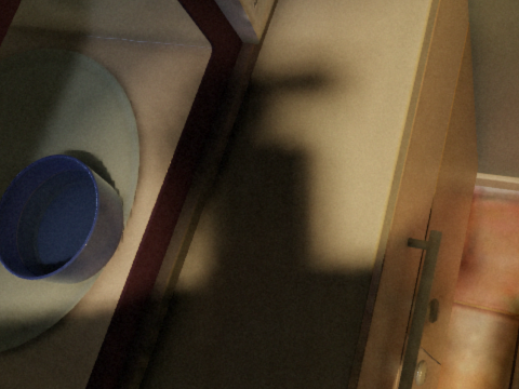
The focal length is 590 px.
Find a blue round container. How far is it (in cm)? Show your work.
Location: (78, 217)
Endpoints: (14, 275), (98, 176)
Size in the image = √((98 − 14)² + (275 − 176)²) = 130 px
Real size ≈ 10.6 cm
Distance from the camera = focal length × real size ÷ size in the image = 590 × 10.6 ÷ 130 = 48.1 cm
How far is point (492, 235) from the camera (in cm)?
131.5
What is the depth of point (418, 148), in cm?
58.8
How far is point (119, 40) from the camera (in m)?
0.596
